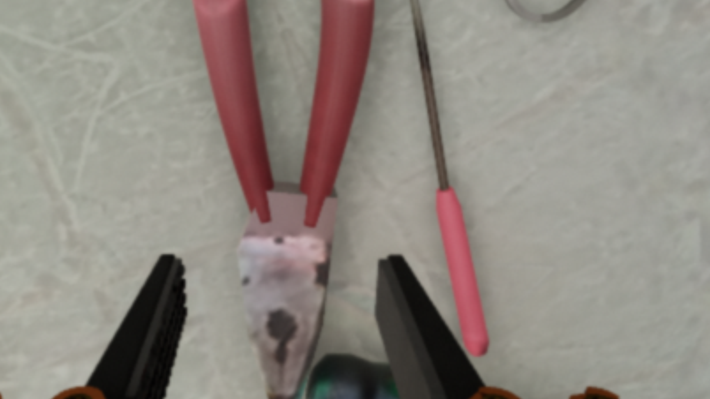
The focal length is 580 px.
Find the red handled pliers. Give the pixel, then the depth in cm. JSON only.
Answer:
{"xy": [287, 225], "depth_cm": 20.4}

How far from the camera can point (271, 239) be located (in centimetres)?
20.5

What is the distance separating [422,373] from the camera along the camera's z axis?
126 mm

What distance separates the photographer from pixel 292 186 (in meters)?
0.207

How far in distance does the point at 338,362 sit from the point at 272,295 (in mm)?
37

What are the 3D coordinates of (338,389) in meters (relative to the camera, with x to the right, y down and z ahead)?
(-0.007, 0.070, 0.216)

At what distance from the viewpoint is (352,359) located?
22.7cm

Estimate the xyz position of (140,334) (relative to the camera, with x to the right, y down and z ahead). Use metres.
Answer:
(-0.050, 0.031, 0.129)

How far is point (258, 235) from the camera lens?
204 millimetres

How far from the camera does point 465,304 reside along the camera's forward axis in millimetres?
230

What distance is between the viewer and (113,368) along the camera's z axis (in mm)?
117

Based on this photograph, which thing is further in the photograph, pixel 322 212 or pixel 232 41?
pixel 322 212

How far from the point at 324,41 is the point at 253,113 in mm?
33

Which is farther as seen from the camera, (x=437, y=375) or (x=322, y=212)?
(x=322, y=212)

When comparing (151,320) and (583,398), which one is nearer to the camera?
(583,398)

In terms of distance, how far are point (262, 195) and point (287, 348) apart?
6.5 cm

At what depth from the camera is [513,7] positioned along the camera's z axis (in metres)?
0.198

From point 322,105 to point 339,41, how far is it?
2.1cm

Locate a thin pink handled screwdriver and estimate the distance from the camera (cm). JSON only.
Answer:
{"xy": [451, 210], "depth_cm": 21.5}
